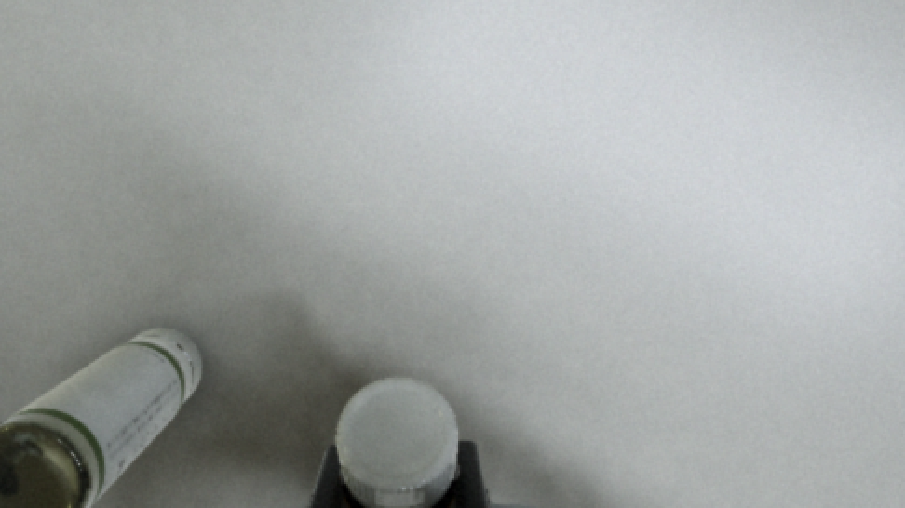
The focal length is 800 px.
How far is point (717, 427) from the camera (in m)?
0.229
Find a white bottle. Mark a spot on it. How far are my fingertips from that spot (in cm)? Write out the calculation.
Where the fingertips would meet: at (402, 484), depth ≈ 18.5 cm
White bottle: at (82, 438), depth ≈ 15.5 cm
Forward = object depth - fingertip depth = 15.5 - 18.5 = -3.0 cm
Right of the fingertips ≈ -6.1 cm
Down from the fingertips ≈ -1.9 cm
Distance = sqrt(forward^2 + right^2 + down^2) = sqrt((-3.0)^2 + (-6.1)^2 + (-1.9)^2) = 7.1 cm
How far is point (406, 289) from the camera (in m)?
0.226
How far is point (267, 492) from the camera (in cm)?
23.3
